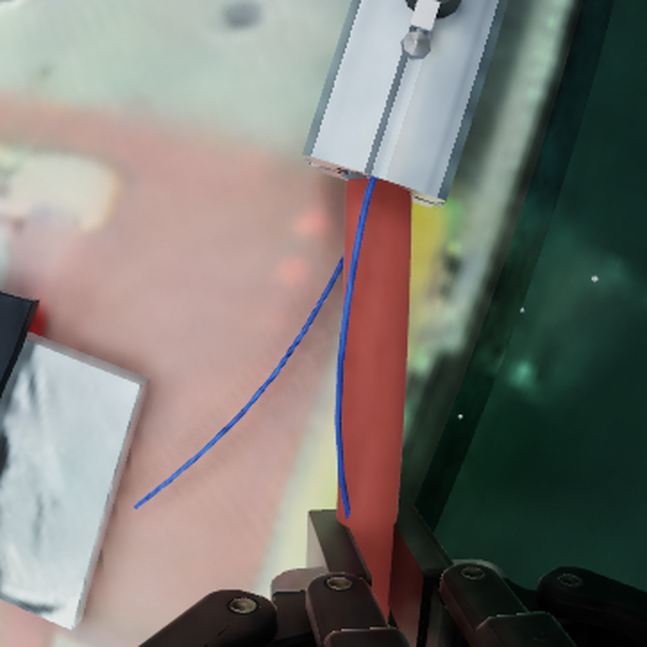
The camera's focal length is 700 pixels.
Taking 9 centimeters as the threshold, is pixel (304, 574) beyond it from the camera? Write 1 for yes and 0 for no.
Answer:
1
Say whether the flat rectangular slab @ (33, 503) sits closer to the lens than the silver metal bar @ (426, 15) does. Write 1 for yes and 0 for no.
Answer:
0
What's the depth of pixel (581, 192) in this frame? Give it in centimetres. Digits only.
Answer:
17.2
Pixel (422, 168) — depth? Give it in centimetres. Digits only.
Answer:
13.1
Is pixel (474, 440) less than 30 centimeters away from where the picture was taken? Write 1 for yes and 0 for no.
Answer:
1
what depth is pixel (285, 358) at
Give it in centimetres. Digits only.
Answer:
16.8
